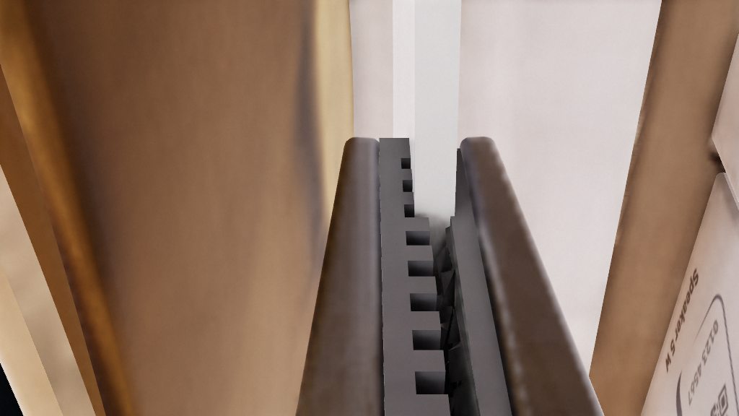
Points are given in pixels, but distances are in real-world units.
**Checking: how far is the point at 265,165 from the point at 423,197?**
11.1 cm

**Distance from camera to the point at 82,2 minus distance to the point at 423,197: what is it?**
2.7 cm

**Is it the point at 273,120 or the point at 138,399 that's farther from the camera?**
the point at 273,120

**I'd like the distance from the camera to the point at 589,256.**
27.3 cm

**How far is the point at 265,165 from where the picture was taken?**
17.6 cm

